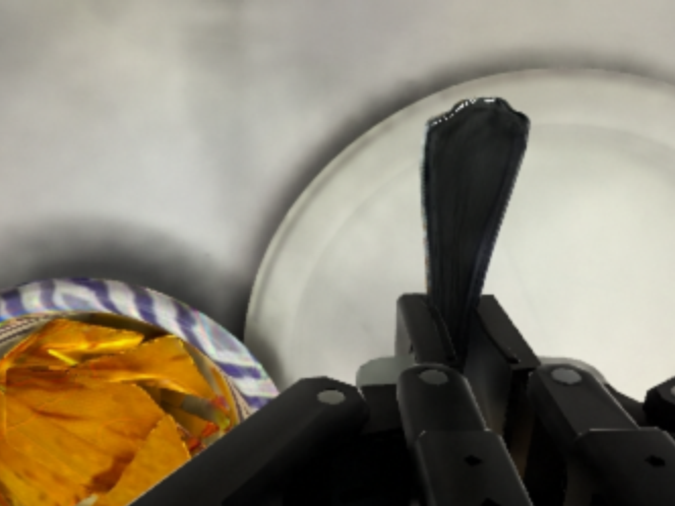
Check whether the width of the corn chip @ (90, 425) is under 1 inch.
[A] No [B] Yes
=> A
Say how far the metal utensil @ (460, 157) is from the corn chip @ (90, 425).
[A] 4.1 inches [B] 7.8 inches
=> B
